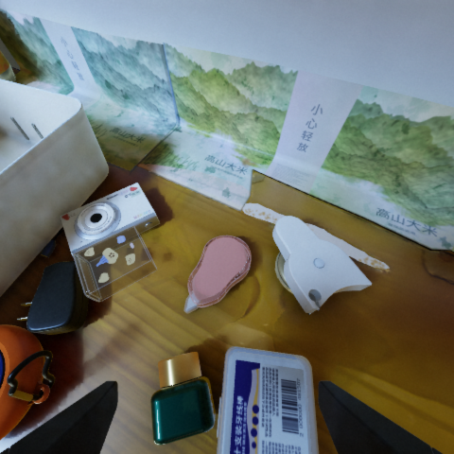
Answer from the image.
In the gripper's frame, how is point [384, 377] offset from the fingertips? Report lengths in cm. right by 13.5 cm, down by 5.6 cm, forward by 8.9 cm
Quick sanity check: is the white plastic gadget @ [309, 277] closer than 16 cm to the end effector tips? yes
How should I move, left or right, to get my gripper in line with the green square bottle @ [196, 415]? left
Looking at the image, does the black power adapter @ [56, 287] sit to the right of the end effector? no
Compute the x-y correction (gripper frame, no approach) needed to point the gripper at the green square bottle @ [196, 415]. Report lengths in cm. left by 1.3 cm, down by 5.1 cm
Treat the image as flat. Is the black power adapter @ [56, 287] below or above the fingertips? above
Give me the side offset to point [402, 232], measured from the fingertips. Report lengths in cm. right by 20.4 cm
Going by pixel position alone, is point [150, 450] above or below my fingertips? below
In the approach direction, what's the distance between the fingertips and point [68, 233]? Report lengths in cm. about 14.3 cm
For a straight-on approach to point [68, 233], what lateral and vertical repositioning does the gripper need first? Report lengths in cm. left by 15.2 cm, up by 5.8 cm
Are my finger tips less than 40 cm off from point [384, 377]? yes
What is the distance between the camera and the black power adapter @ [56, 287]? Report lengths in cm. about 19.7 cm
